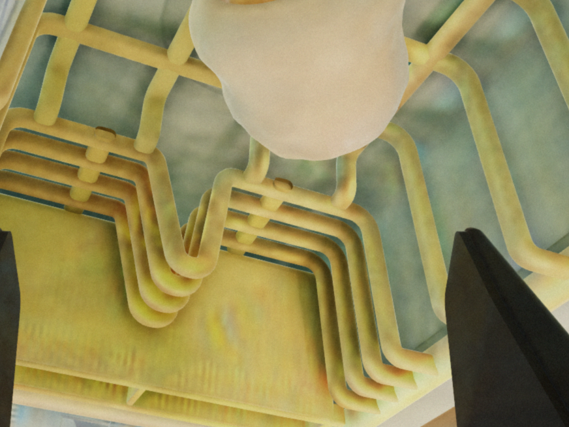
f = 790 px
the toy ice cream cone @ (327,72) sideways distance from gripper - 17 mm to the right
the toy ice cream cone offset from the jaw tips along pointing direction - 45 mm
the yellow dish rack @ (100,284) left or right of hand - left
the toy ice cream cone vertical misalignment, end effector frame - 8 mm up
